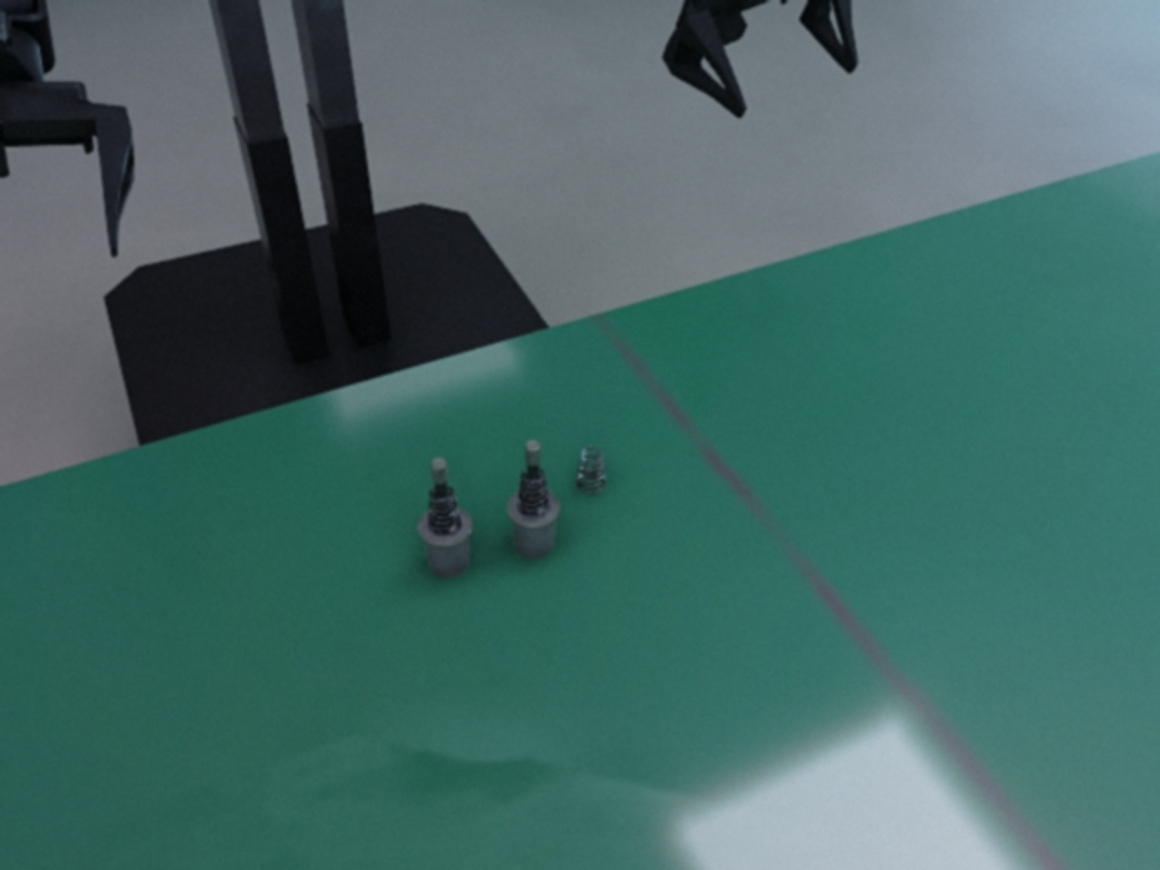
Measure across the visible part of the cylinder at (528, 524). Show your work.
Real size ~ 2.6 cm
Opposite edges: (511, 524), (556, 524)
Size in pixels = 556 - 511 = 45 px
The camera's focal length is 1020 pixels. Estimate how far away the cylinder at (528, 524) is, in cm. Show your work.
Depth = focal length * real size / size in pixels = 1020 * 2.6 / 45 = 58.9 cm
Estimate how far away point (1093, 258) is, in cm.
84.0
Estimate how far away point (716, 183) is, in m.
2.33
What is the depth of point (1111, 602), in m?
0.59
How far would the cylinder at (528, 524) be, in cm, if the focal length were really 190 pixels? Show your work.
Depth = focal length * real size / size in pixels = 190 * 2.6 / 45 = 11.0 cm
